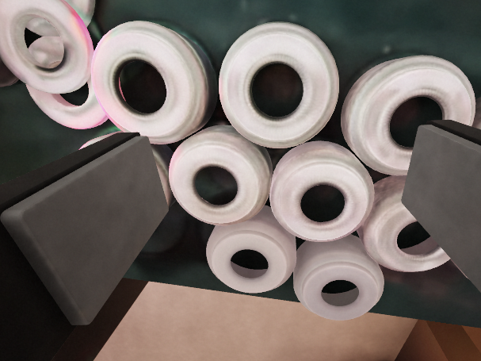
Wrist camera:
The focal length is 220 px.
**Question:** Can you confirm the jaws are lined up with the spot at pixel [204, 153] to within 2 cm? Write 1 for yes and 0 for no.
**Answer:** 0

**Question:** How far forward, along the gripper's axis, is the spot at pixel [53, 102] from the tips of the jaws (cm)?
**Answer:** 9.2 cm

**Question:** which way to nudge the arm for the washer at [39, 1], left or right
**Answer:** left

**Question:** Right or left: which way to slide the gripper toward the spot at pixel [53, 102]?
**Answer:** left

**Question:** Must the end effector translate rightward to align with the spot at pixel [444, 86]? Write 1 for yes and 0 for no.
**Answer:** 1

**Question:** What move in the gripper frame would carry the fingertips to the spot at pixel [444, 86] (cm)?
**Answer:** 8.3 cm right / 1.9 cm up / 5.6 cm forward

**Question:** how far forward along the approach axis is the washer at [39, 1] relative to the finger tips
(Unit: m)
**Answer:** 0.089 m

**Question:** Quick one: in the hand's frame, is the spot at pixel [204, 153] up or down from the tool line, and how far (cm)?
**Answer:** 2.0 cm down

